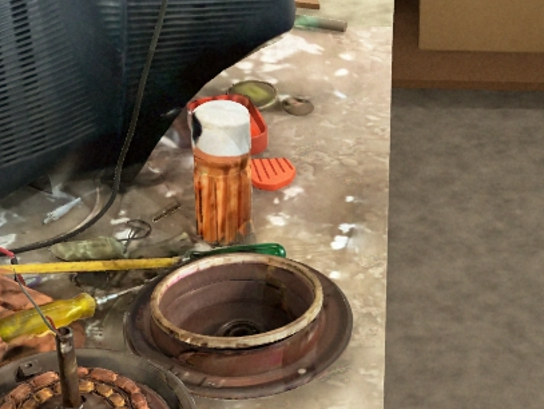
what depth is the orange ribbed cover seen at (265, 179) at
Approximately 1.61 m
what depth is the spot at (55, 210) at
Approximately 1.58 m
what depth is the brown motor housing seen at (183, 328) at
Approximately 1.41 m
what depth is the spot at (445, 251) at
Approximately 2.84 m
